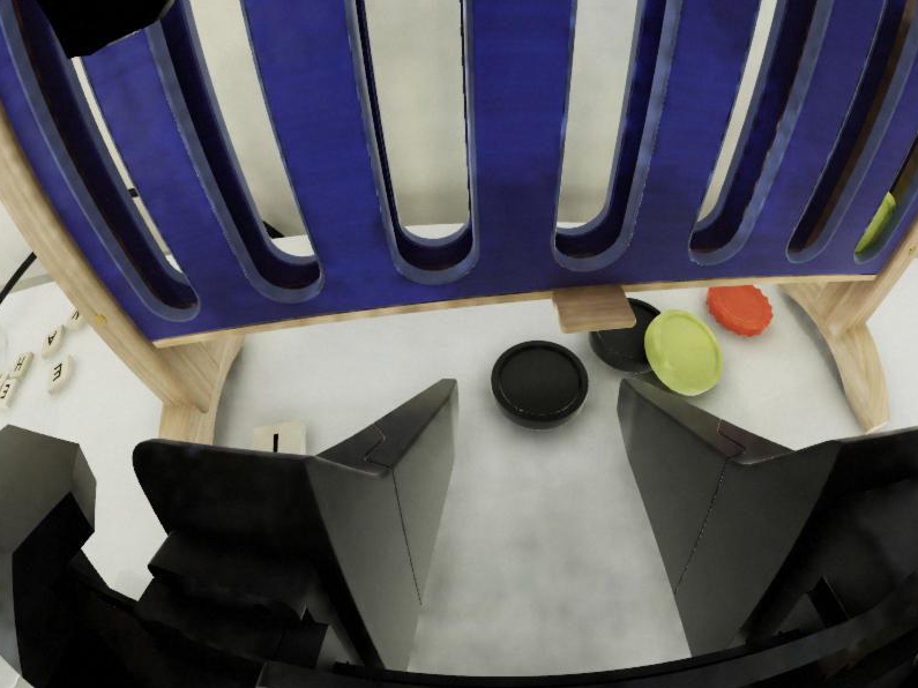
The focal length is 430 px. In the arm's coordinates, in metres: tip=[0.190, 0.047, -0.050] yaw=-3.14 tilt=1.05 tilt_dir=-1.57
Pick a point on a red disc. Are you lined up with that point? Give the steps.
Red disc: at (733, 313)
Spot straight below the gripper: (533, 439)
Gap right in the image ≈ 0.087 m
Gap up in the image ≈ 0.052 m
Image right, in the arm's axes = (cos(yaw), sin(yaw)) = (cos(-3.14), sin(-3.14)) = (-1.000, -0.002)
Image up, in the arm's axes = (-sin(yaw), cos(yaw)) = (0.002, -1.000)
Move = gap right × image right + gap up × image up = 0.087 × (-1.000, -0.002) + 0.052 × (0.002, -1.000) = (-0.087, -0.052) m
New position = tip + move = (0.190, 0.047) + (-0.087, -0.052) = (0.103, -0.005) m
Distance to move = √((-0.087)² + (-0.052)²) = 0.101 m
Lined up (within 0.02 m)? 0.101 ≥ 0.02, so no
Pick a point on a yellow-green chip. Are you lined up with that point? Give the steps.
Yellow-green chip: at (694, 350)
Spot straight below the gripper: (533, 439)
Gap right in the image ≈ 0.059 m
Gap up in the image ≈ 0.029 m
Image right, in the arm's axes = (cos(yaw), sin(yaw)) = (cos(-3.14), sin(-3.14)) = (-1.000, -0.002)
Image up, in the arm's axes = (-sin(yaw), cos(yaw)) = (0.002, -1.000)
Move = gap right × image right + gap up × image up = 0.059 × (-1.000, -0.002) + 0.029 × (0.002, -1.000) = (-0.059, -0.029) m
New position = tip + move = (0.190, 0.047) + (-0.059, -0.029) = (0.131, 0.018) m
Distance to move = √((-0.059)² + (-0.029)²) = 0.066 m
Lined up (within 0.02 m)? 0.066 ≥ 0.02, so no
